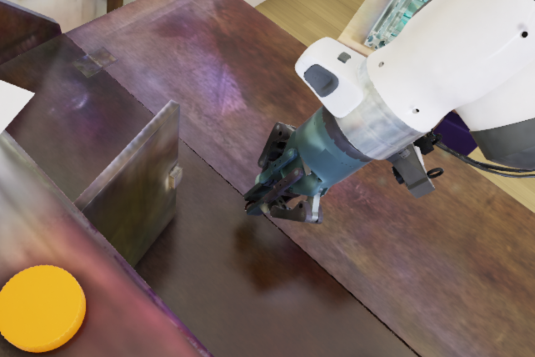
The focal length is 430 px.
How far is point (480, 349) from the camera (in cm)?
55.0
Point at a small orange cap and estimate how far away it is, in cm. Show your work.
Position in the image: (52, 301)
Endpoints: (10, 278), (70, 338)
Span in pixels = sqrt((70 - 10)^2 + (338 - 278)^2) = 85 px
True span: about 5.2 cm
Depth = focal length * true span / span in pixels = 430 * 5.2 / 85 = 26.3 cm
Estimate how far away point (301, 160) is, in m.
0.473
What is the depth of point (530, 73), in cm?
36.3
